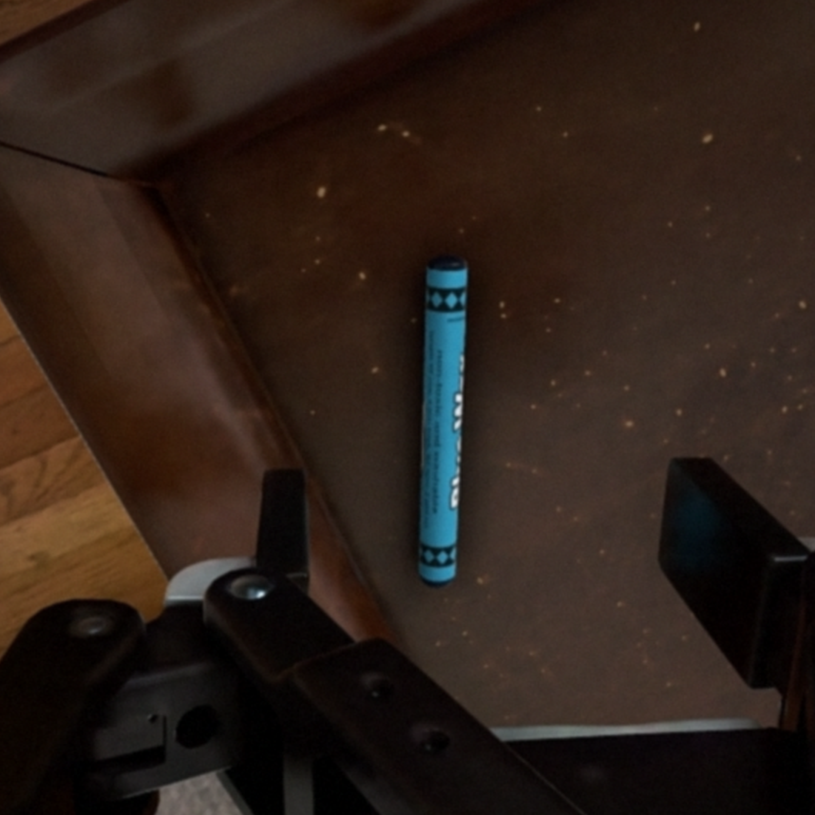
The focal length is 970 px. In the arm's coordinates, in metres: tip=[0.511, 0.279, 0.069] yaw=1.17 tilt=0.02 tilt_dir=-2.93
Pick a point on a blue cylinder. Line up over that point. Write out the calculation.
Blue cylinder: at (433, 556)
Going straight down, the gripper lands at: (446, 423)
Error right in the picture ≈ -0.002 m
Error up in the picture ≈ -0.032 m
Picture right, in the arm's axes = (cos(yaw), sin(yaw)) = (cos(1.17), sin(1.17)) = (0.390, 0.921)
Picture up, in the arm's axes = (-sin(yaw), cos(yaw)) = (-0.921, 0.390)
Move = error right × picture right + error up × picture up = -0.002 × (0.390, 0.921) + (-0.032) × (-0.921, 0.390) = (0.029, -0.014) m
Goal = tip + move = (0.511, 0.279) + (0.029, -0.014) = (0.540, 0.265) m
Distance to move = √(0.029² + (-0.014)²) = 0.032 m
Lined up before the move (within 0.02 m)? 0.032 ≥ 0.02, so no
